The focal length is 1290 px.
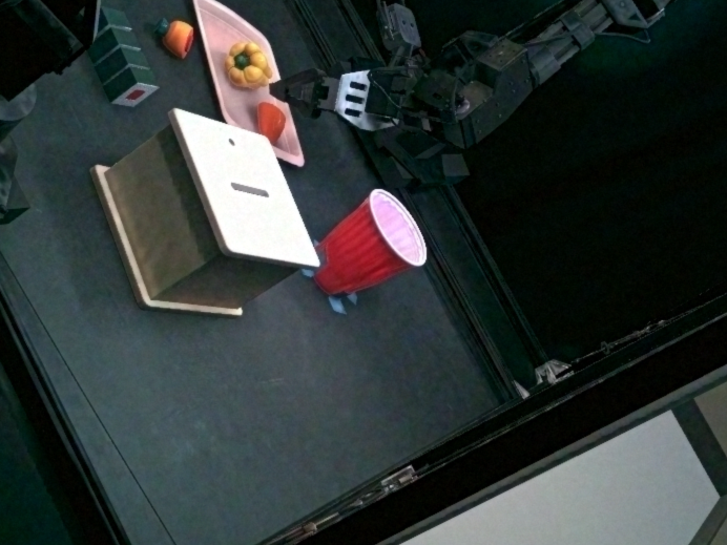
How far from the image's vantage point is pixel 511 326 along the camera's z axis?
6.252ft

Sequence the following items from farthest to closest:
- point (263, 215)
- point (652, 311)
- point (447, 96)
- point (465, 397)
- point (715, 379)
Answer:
1. point (652, 311)
2. point (465, 397)
3. point (447, 96)
4. point (263, 215)
5. point (715, 379)

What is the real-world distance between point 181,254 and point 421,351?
1.716 feet

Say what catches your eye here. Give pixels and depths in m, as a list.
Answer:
- dark green block [136,89]: 1.295 m
- red plastic party cup [361,249]: 1.422 m

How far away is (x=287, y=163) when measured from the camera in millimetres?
1562

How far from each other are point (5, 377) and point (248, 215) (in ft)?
0.946

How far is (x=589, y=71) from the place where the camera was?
6.275ft

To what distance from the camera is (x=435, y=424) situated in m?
1.534

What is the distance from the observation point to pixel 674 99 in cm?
181.7

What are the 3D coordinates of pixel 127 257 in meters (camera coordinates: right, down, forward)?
(-0.213, -0.013, 1.172)

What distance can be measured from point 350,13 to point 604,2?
56.7 cm

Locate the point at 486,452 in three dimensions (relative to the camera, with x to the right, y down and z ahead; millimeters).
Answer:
(62, 90, 648)

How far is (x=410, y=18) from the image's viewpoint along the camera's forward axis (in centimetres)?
146.9

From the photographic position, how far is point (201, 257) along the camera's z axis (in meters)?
1.140

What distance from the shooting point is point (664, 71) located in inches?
72.90

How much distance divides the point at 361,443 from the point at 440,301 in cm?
40.7

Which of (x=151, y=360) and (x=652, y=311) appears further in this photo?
(x=652, y=311)
